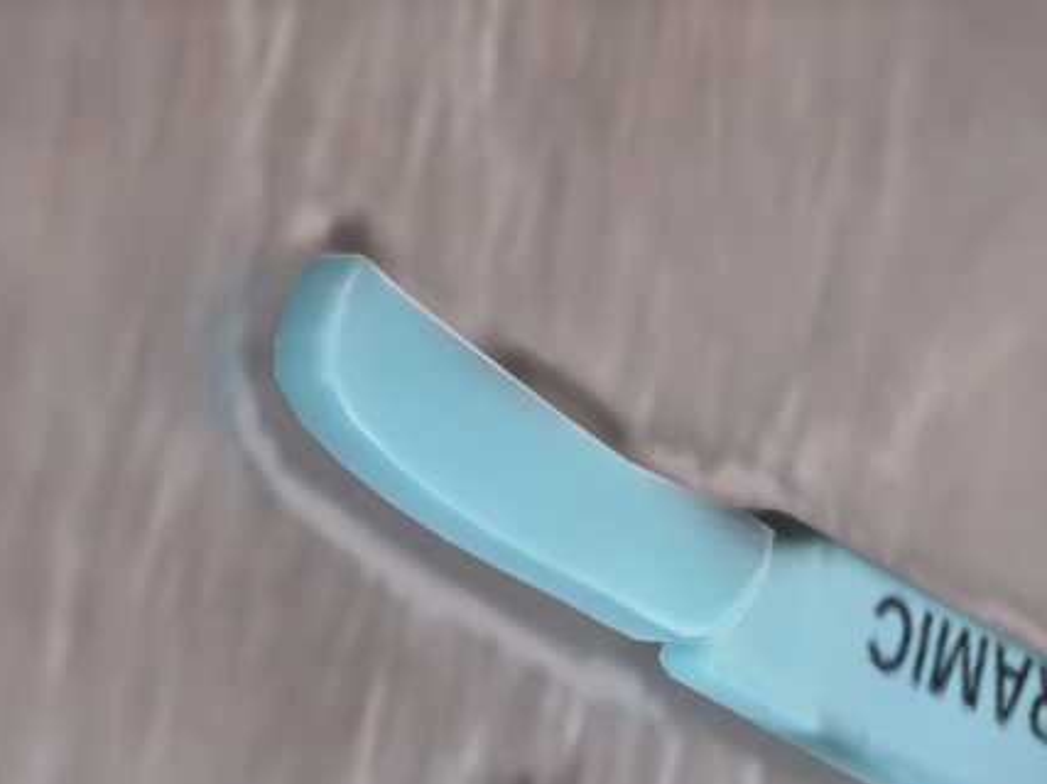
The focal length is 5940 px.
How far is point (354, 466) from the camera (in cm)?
56.1
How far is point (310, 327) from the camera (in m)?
0.552
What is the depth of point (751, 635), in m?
0.600
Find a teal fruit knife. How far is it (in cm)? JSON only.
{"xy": [528, 454], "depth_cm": 57.1}
